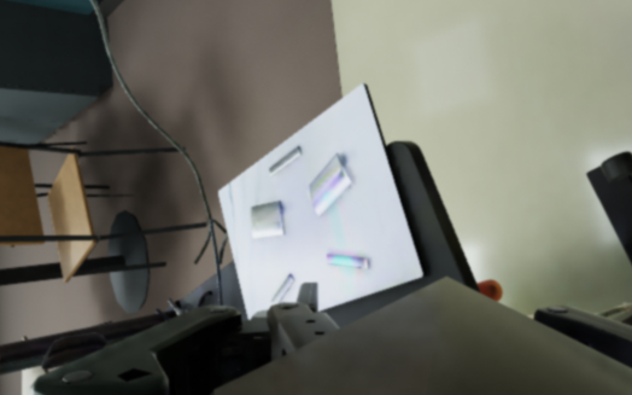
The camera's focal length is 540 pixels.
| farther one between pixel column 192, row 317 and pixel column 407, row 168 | Pixel column 407, row 168. |
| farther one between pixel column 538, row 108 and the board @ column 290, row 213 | Pixel column 538, row 108. |
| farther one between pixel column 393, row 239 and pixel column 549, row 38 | Pixel column 549, row 38. |
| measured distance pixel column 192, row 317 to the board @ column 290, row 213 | 48 centimetres. |
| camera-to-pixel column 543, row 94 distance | 118 centimetres. |
